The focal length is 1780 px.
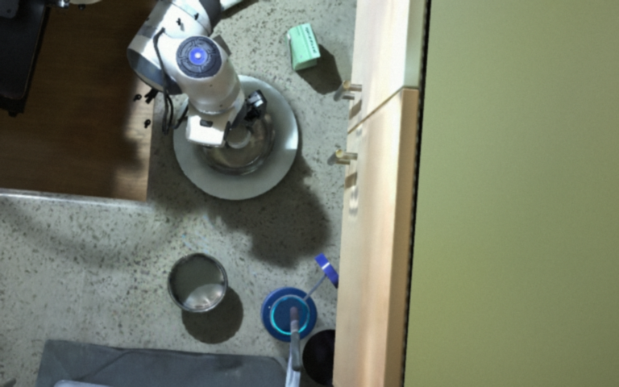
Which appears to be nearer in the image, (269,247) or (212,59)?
(212,59)

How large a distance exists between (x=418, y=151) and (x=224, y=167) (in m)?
1.347

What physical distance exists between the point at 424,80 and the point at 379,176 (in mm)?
152

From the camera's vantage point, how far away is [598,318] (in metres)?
1.845

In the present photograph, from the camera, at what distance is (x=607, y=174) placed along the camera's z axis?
72.84 inches

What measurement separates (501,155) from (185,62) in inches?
39.12

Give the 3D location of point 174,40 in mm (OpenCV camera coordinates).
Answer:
(-210, -238, 2775)

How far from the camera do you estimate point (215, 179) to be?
3.174m

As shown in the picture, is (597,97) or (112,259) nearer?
(597,97)

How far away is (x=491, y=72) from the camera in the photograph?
6.061ft

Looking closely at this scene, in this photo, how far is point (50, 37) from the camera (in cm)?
405.2

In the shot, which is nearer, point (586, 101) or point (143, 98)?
point (586, 101)

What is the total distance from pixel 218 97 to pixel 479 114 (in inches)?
39.90

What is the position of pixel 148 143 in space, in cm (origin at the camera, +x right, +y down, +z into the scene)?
(-36.6, -11.3, 405.4)

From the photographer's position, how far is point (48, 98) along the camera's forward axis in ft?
13.278

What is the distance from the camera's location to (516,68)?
184.9 centimetres

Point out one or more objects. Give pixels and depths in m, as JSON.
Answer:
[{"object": "green carton", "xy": [302, 58], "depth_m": 3.096}, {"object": "cabinet door", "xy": [371, 332], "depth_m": 2.019}, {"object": "blue water bottle", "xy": [281, 303], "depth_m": 3.187}, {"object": "silver container", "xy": [198, 295], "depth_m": 3.180}]

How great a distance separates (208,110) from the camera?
284.9 centimetres
